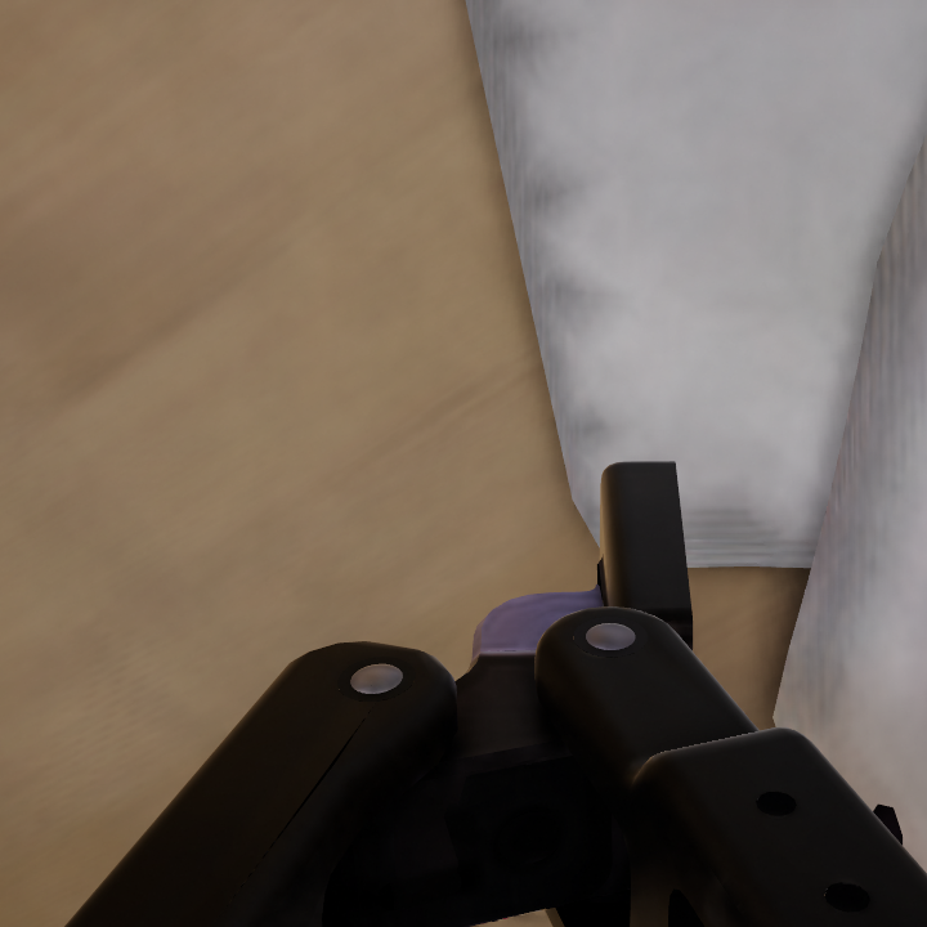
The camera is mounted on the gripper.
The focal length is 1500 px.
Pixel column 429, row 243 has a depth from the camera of 193 mm.
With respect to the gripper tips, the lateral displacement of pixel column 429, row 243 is 52 mm left.
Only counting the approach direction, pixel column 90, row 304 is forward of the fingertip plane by 37 mm.
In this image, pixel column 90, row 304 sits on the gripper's left.
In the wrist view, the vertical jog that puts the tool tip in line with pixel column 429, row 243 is 23 mm up.
